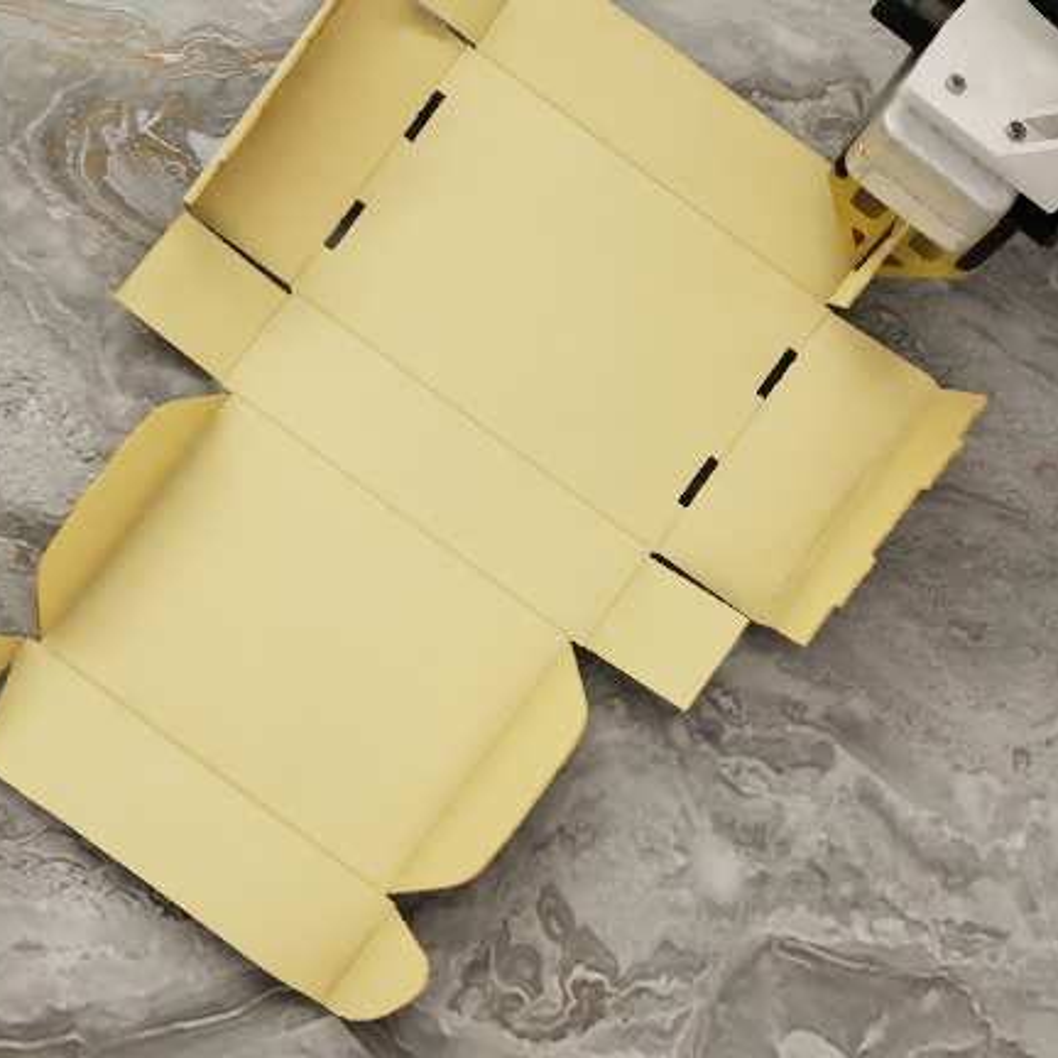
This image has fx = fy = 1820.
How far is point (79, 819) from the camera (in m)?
0.569
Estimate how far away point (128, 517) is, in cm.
58.5
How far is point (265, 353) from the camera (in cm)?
59.9
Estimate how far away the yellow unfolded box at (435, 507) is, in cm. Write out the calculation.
Real span ~ 31.7 cm
Edges: (156, 888), (738, 95)
Apparent span = sqrt((738 - 156)**2 + (888 - 95)**2) = 984 px
Depth = focal length * real span / apparent span = 1820 * 31.7 / 984 = 58.6 cm
